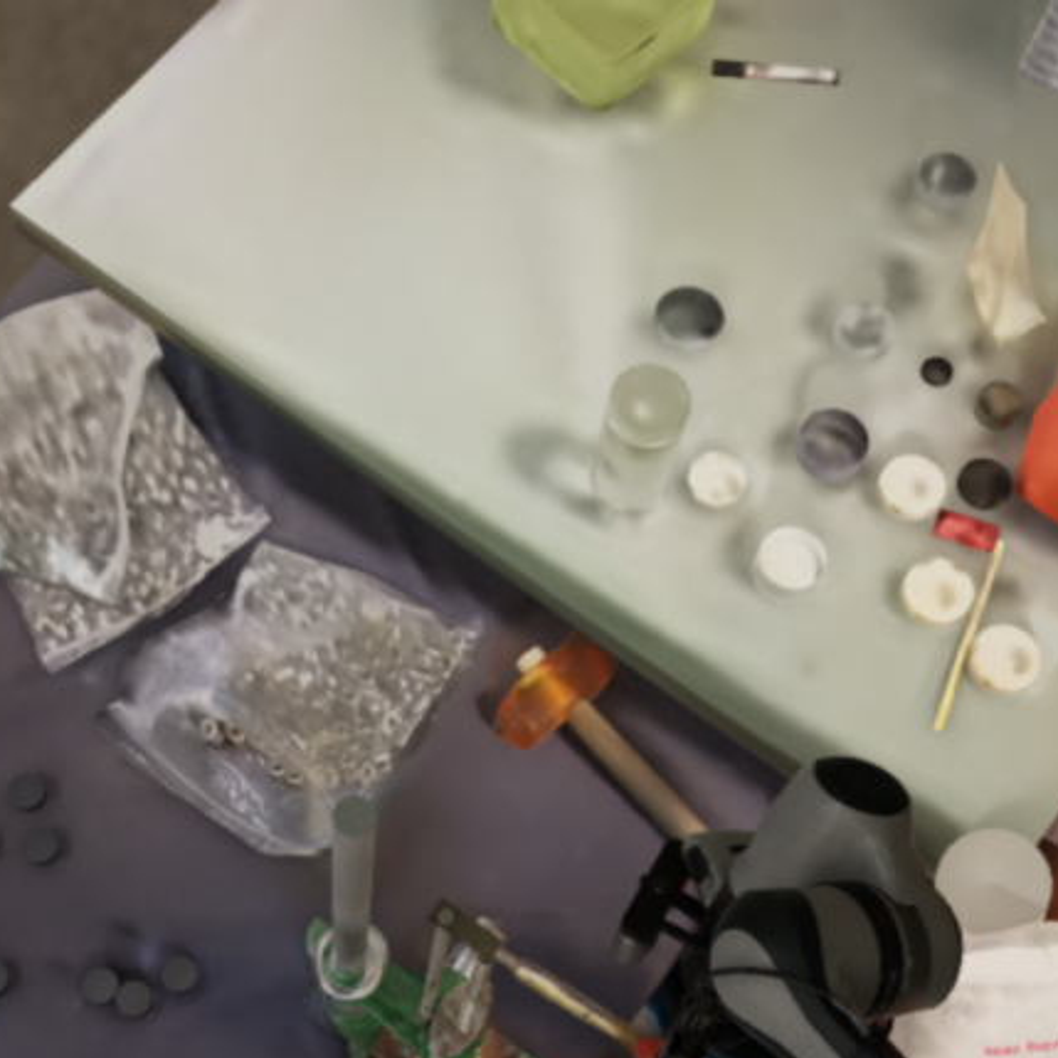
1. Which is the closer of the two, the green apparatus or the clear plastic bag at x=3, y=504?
the green apparatus
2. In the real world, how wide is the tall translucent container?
~0.2 feet
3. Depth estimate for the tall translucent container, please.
~6.0 feet
